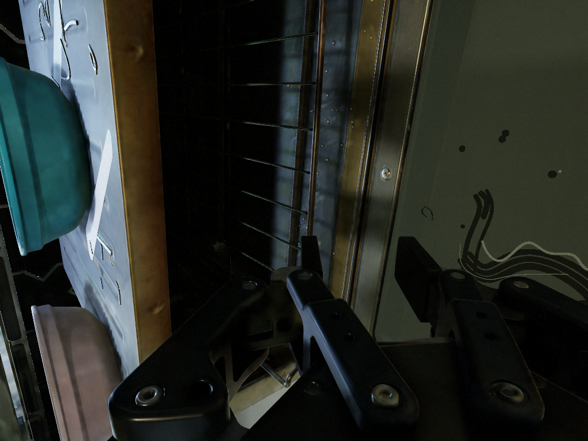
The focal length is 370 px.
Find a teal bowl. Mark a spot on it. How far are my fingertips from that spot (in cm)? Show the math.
Where the fingertips would meet: pixel (354, 257), depth ~ 17.3 cm
Teal bowl: pixel (55, 208), depth ~ 20.1 cm
Forward = object depth - fingertip depth = 20.1 - 17.3 = 2.8 cm
Right of the fingertips ~ -15.9 cm
Down from the fingertips ~ -2.4 cm
Distance = sqrt(forward**2 + right**2 + down**2) = sqrt(2.8**2 + (-15.9)**2 + (-2.4)**2) = 16.3 cm
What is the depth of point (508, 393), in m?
0.072
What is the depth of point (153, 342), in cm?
20.7
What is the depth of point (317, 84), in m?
0.213
